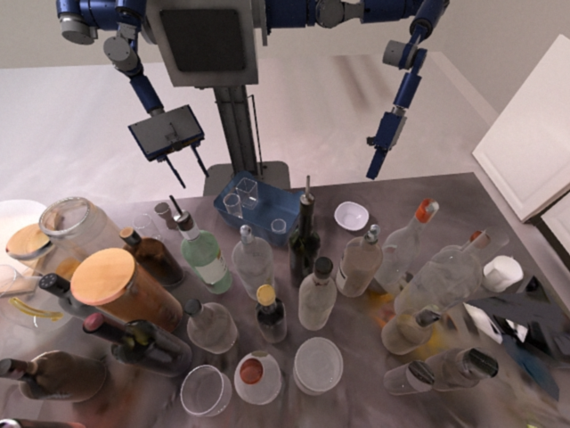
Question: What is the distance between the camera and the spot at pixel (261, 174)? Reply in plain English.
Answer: The depth is 162.3 centimeters.

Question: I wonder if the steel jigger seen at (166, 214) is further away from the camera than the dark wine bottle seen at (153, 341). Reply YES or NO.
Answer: YES

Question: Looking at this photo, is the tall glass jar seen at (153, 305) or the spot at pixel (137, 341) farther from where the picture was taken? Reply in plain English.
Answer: The tall glass jar seen at (153, 305).

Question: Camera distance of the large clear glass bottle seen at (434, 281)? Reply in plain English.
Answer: Around 49.6 centimeters.

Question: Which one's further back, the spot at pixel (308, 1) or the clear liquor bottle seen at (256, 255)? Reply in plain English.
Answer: The spot at pixel (308, 1) is further.

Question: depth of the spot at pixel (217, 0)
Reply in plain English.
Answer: The camera is 73.8 centimeters from the spot at pixel (217, 0).

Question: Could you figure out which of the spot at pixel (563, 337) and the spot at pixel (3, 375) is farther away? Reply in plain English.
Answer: The spot at pixel (563, 337) is farther.

